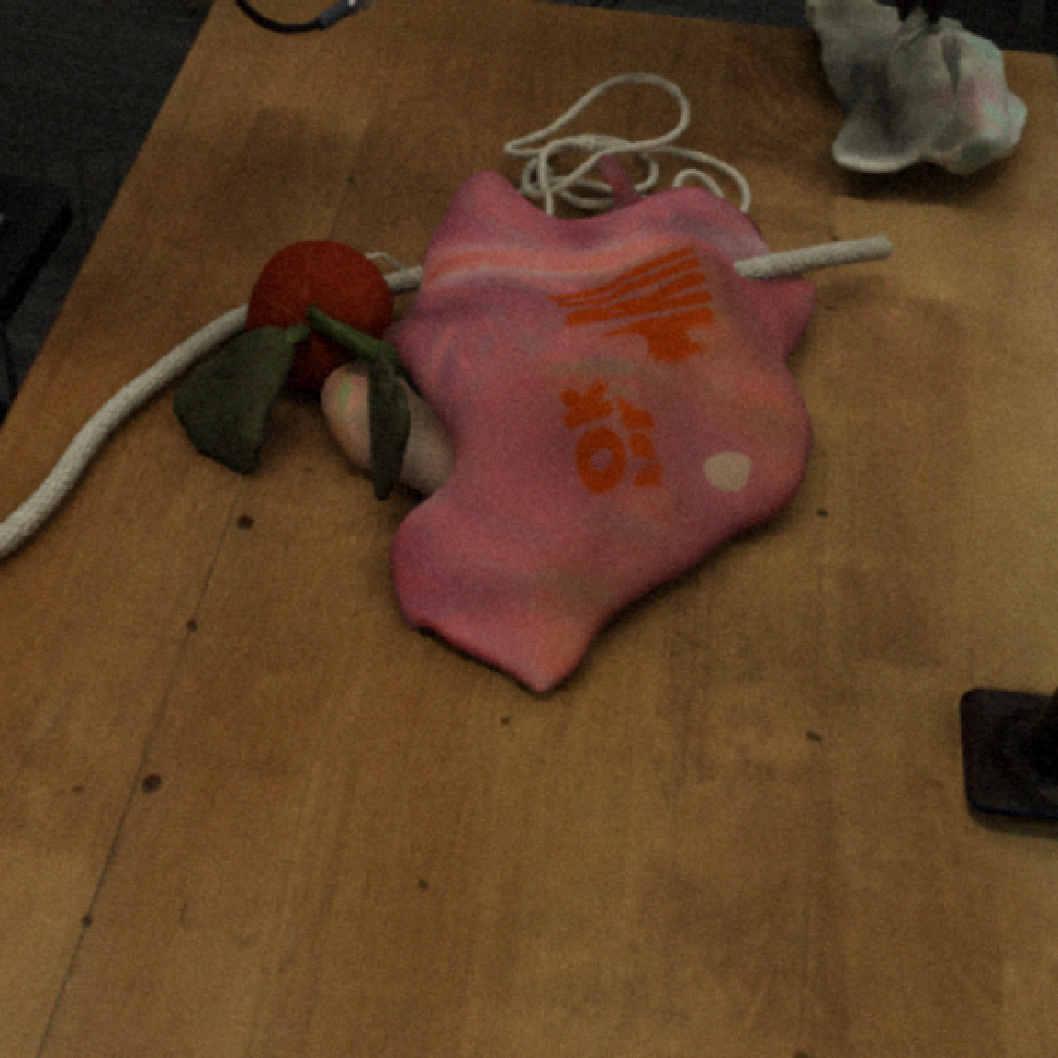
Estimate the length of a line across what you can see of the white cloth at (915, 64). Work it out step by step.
Real size ≈ 9.9 cm
Endpoints: (915, 7), (915, 163)
Size in the image = 163 − 7 = 156 px
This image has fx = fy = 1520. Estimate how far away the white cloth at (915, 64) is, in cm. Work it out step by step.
Distance = focal length × real size ÷ size in the image = 1520 × 9.9 ÷ 156 = 96.5 cm
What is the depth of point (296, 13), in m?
1.10
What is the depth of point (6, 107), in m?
2.49
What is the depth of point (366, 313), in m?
0.81
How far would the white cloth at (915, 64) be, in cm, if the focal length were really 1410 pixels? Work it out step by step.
Distance = focal length × real size ÷ size in the image = 1410 × 9.9 ÷ 156 = 89.5 cm
